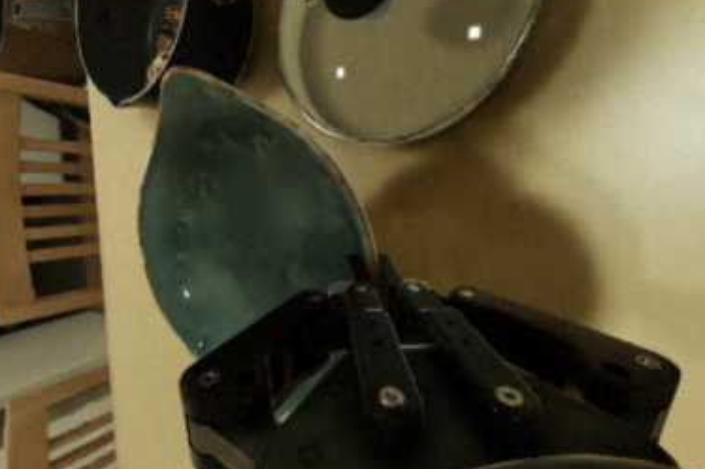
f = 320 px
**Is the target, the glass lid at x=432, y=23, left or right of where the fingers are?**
right

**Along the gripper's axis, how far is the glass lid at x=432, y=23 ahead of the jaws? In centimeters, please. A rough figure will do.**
8 centimeters

